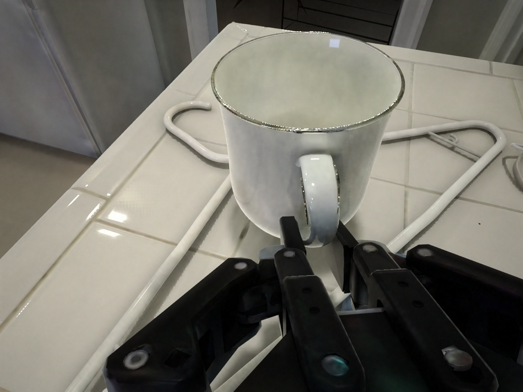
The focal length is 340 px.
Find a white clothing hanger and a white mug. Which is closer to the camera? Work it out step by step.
White clothing hanger: pixel (92, 363), depth ≈ 16.4 cm
White mug: pixel (293, 105), depth ≈ 21.9 cm
Depths: 16.4 < 21.9
Answer: white clothing hanger
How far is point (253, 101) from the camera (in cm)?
20.5
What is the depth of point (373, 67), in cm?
17.7
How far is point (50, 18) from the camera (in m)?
1.13
